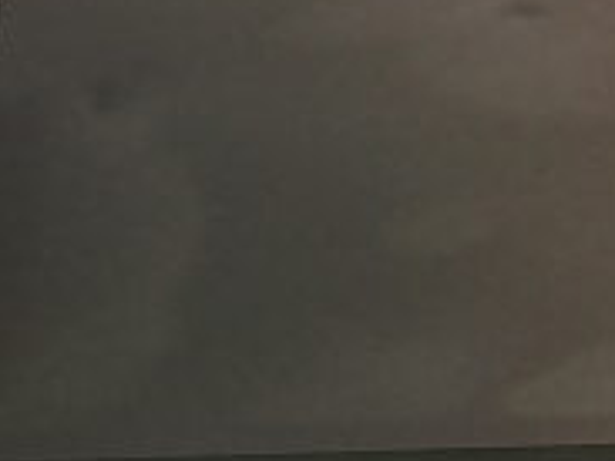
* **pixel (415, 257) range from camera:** 3.2 m
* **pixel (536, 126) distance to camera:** 3.1 m
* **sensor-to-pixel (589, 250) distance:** 3.2 m
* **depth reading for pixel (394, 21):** 2.9 m
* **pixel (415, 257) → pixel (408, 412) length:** 0.2 m
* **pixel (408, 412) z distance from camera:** 3.4 m
